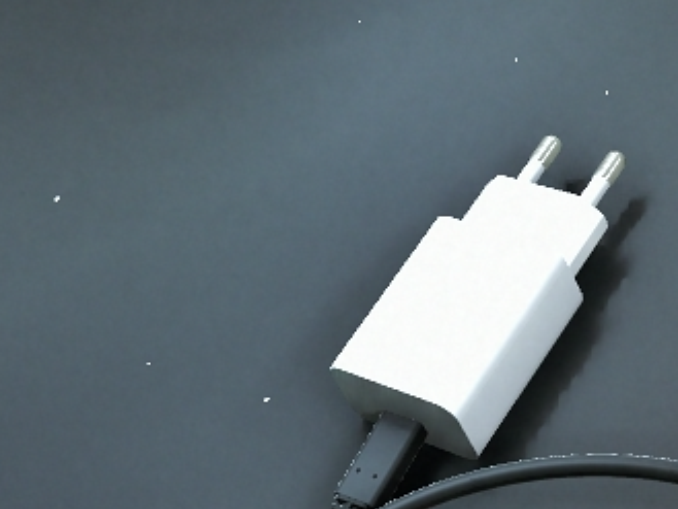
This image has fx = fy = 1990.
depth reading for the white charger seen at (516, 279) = 45.5 cm
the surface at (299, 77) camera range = 56.6 cm
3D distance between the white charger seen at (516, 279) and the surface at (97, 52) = 20.5 cm
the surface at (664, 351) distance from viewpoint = 45.5 cm
